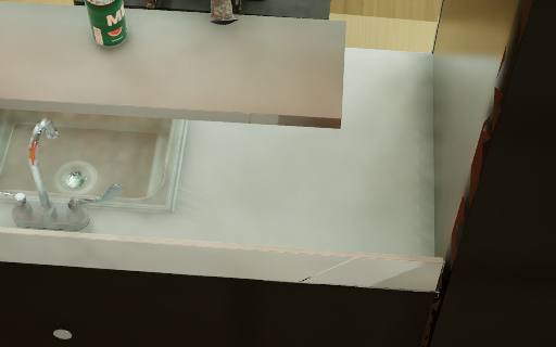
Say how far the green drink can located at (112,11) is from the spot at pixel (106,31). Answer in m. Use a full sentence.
The segment joining the green drink can located at (112,11) and the spot at pixel (106,31) has a length of 0.05 m.
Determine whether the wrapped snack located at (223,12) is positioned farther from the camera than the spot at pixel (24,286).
No.
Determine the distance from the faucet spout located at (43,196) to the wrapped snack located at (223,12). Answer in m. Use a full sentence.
The faucet spout located at (43,196) and the wrapped snack located at (223,12) are 0.58 m apart.
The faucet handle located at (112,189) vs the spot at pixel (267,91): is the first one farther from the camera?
Yes.
